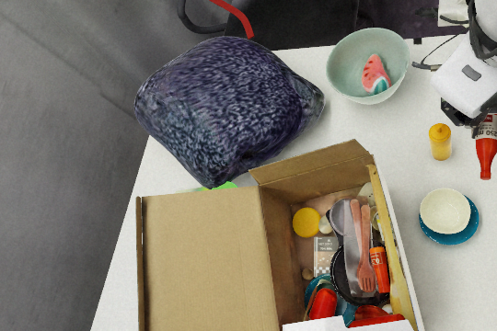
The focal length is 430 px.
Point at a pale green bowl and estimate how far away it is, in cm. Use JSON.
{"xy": [341, 79], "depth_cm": 92.0}
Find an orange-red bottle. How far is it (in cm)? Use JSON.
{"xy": [381, 258], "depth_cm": 72.6}
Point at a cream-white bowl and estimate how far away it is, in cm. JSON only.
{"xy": [438, 204], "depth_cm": 77.5}
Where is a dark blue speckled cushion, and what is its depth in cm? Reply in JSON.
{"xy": [235, 86], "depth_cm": 84.2}
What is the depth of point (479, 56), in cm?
41.1
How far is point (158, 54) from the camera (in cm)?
155.3
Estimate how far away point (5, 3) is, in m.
1.02
